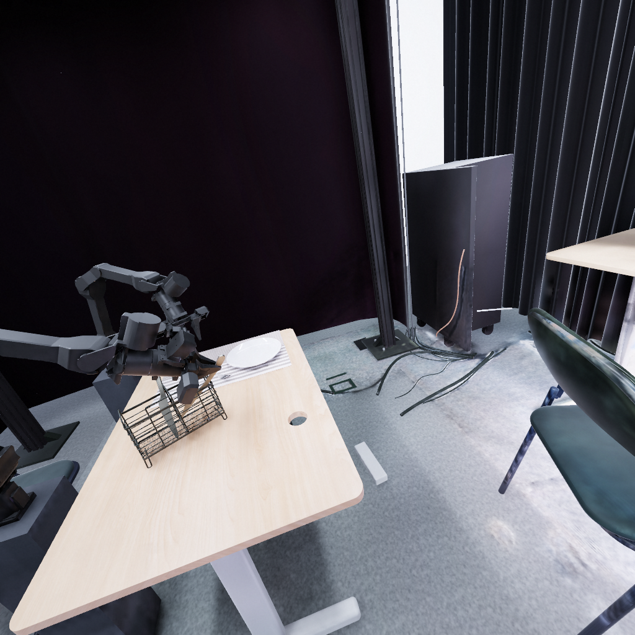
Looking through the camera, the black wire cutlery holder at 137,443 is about 70.6 cm away.
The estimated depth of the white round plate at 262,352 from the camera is 108.5 cm.
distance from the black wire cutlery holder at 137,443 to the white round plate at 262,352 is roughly 47.8 cm
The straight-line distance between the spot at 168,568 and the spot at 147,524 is 11.2 cm.
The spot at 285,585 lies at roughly 93.7 cm from the camera.
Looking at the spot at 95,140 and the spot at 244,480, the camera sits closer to the spot at 244,480.
